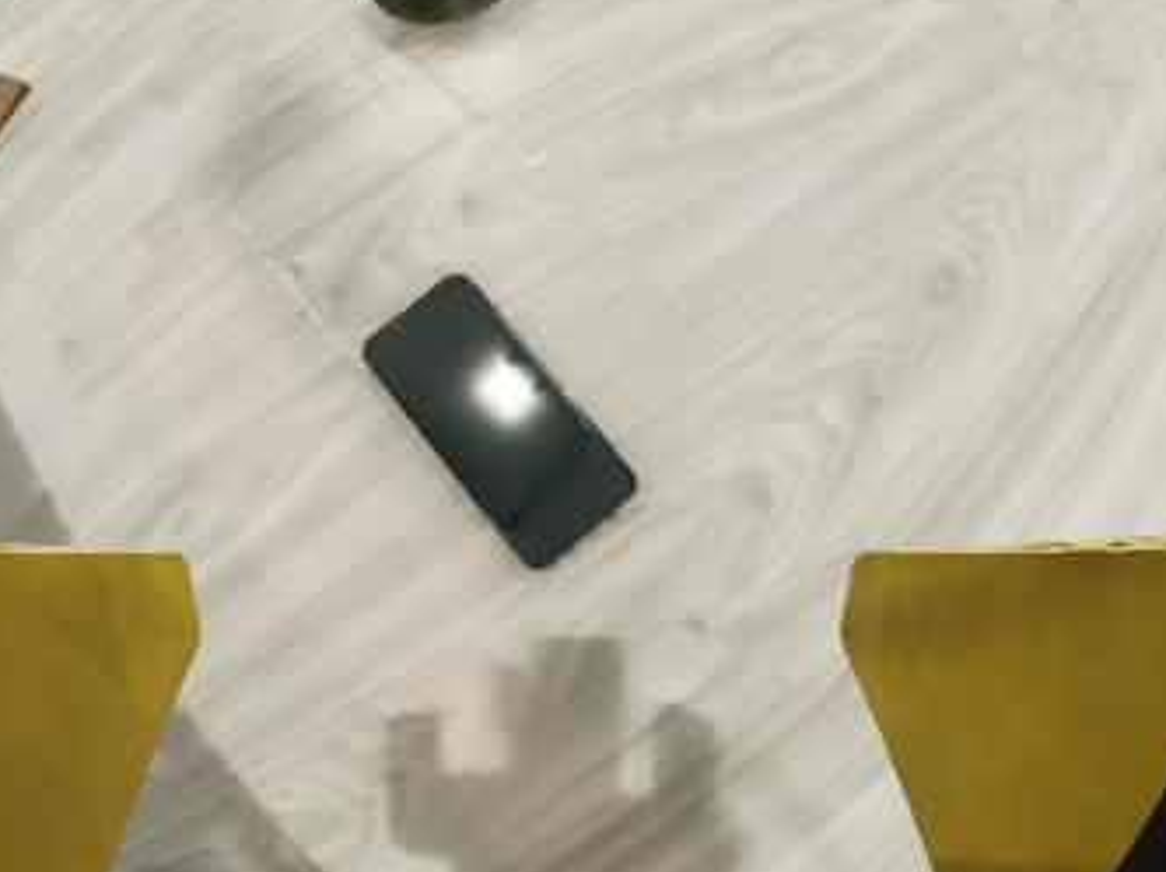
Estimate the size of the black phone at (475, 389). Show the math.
Physical size ≈ 14.8 cm
Edges: (407, 304), (589, 531)
Size in pixels = √((589 − 407)² + (531 − 304)²) = 291 px
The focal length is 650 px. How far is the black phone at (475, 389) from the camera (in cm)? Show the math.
Distance = focal length × physical size / size in pixels = 650 × 14.8 / 291 = 33.1 cm
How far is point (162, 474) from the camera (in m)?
0.327
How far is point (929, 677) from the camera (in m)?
0.063
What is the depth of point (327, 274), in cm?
34.2
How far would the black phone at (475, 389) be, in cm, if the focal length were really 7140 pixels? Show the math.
Distance = focal length × physical size / size in pixels = 7140 × 14.8 / 291 = 363.1 cm
